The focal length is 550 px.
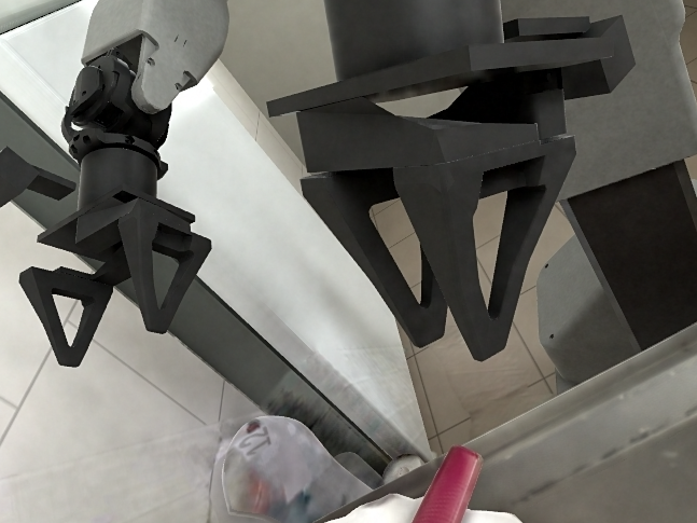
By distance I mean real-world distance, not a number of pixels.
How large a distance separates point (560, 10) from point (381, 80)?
0.346 meters

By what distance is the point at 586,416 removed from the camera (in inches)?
9.66

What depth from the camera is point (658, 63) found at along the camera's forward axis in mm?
432

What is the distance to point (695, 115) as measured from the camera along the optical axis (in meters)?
0.456

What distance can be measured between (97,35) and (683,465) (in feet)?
1.770

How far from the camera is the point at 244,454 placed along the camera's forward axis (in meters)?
0.825

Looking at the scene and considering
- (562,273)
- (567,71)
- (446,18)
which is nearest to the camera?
(446,18)

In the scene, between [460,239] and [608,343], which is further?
[608,343]

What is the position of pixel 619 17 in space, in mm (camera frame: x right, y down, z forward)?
(110, -98, 214)

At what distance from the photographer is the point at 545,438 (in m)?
0.250

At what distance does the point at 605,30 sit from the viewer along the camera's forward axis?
209mm

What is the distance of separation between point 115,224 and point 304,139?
242 mm

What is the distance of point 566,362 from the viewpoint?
0.973 metres

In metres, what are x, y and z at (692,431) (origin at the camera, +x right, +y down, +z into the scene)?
(0.142, 0.070, 0.221)

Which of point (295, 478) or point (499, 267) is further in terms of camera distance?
point (295, 478)

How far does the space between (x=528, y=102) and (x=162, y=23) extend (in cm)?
40.9

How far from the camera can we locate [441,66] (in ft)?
0.438

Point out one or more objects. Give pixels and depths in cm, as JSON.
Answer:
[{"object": "red-handled utensil", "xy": [443, 492], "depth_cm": 22.2}]
